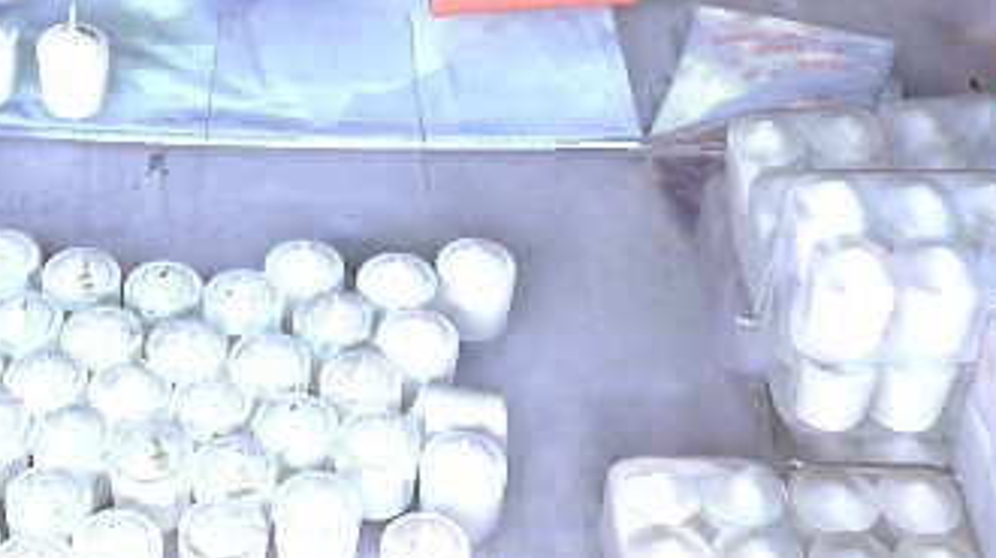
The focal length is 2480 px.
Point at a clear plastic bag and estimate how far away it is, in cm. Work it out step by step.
Position in the image: (276, 88)
Endpoints: (208, 100), (419, 109)
Span in the image = √((419 - 208)² + (109 - 100)²) = 211 px
Real span ≈ 11.4 cm
Depth = focal length · real span / span in the image = 2480 · 11.4 / 211 = 134.0 cm
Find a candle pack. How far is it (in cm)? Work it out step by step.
Position in the image: (946, 236)
Endpoints: (925, 169), (925, 361)
Span in the image = 361 - 169 = 192 px
Real span ≈ 8.6 cm
Depth = focal length · real span / span in the image = 2480 · 8.6 / 192 = 111.1 cm
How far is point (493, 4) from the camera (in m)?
1.416
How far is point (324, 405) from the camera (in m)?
1.132
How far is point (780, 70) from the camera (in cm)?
135.5
